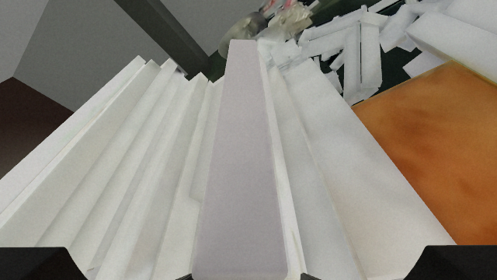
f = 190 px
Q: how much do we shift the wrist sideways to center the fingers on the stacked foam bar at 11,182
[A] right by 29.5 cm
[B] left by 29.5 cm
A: [B]
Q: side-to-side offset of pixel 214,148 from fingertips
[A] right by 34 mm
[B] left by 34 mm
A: [B]
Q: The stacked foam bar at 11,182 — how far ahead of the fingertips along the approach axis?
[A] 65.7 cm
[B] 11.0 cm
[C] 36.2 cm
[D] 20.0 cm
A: [B]
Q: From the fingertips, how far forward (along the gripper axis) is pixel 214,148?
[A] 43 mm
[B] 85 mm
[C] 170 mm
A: [B]
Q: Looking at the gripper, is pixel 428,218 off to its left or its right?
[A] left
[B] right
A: [B]
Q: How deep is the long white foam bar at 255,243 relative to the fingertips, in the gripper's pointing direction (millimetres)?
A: 7 mm
